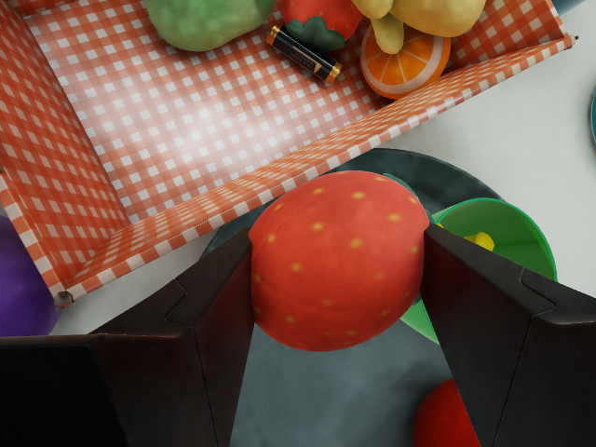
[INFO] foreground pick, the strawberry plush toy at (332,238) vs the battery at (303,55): the strawberry plush toy
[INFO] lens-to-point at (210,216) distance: 152 mm
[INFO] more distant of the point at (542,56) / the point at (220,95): the point at (220,95)
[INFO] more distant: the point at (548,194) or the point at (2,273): the point at (548,194)
